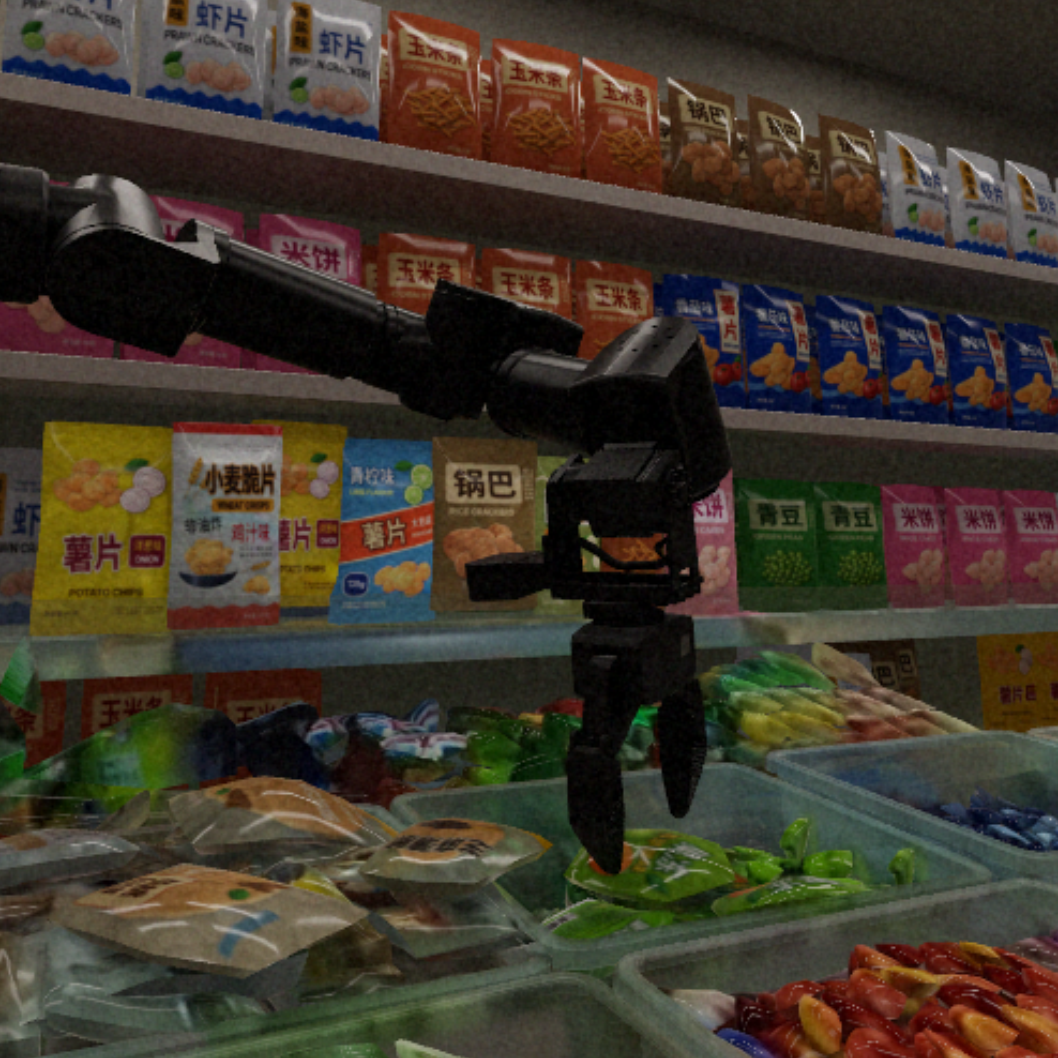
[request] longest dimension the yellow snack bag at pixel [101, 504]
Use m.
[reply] 0.23 metres.
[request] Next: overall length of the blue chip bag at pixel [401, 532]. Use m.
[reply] 0.23 metres.
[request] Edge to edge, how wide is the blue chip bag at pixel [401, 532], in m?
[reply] 0.14 metres.
